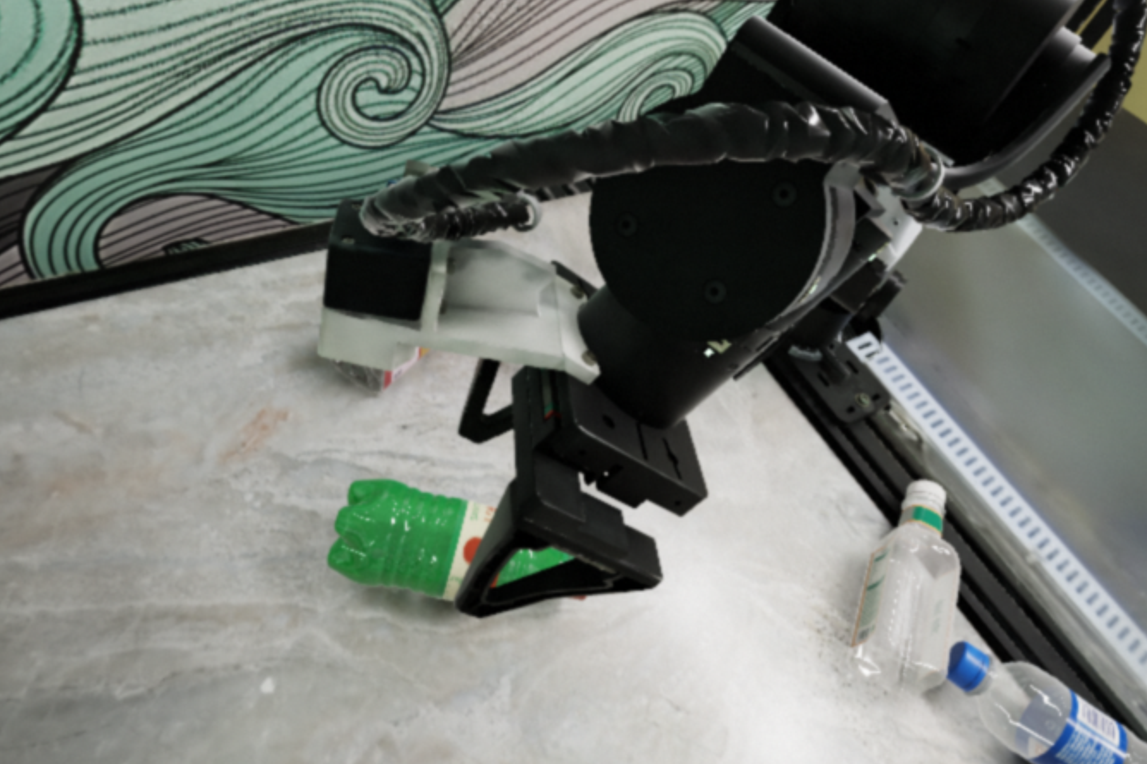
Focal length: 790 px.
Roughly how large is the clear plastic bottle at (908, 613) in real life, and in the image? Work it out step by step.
True size ≈ 15.2 cm
Opposite edges: (891, 691), (934, 498)
Size in the image = sqrt((934 - 891)^2 + (691 - 498)^2) = 198 px
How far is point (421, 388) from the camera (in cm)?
59.5
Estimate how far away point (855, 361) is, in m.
0.730
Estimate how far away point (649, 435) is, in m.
0.281
